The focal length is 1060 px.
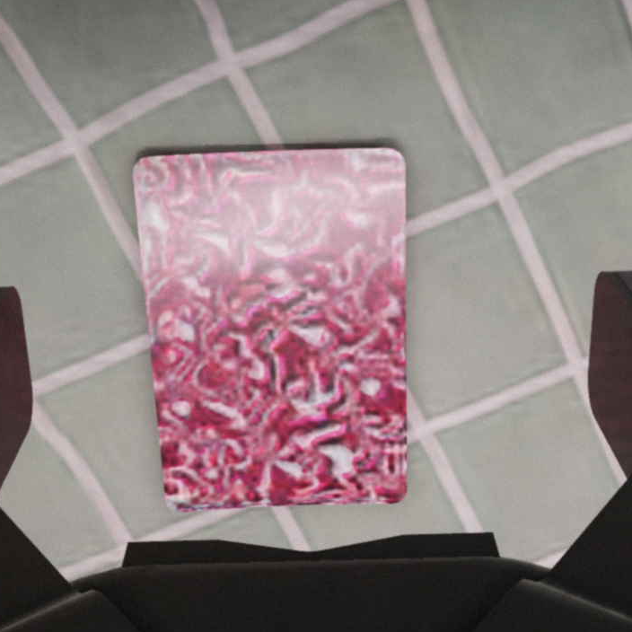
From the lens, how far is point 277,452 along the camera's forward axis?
0.811 feet

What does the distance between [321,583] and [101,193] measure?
155 millimetres

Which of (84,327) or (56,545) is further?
(56,545)

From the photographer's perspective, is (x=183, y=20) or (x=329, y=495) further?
(x=329, y=495)

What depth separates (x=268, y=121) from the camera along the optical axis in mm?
218

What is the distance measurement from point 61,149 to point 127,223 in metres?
0.021

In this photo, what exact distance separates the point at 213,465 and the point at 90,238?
0.060 metres

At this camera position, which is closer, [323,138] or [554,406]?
[323,138]

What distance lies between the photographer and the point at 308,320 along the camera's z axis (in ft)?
0.767

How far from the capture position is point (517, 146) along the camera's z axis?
0.726 feet

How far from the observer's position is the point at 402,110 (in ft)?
0.715

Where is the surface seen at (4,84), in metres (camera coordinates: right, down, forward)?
(-0.064, -0.047, 0.215)

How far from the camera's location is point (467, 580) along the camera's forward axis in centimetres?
8.4

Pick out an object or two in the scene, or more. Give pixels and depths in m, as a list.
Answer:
- pink patterned rectangle (216, 232): 0.225 m

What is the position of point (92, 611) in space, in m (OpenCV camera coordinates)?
(-0.014, 0.019, 0.068)

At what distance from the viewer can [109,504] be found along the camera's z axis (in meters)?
0.255

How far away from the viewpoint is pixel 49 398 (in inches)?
9.60
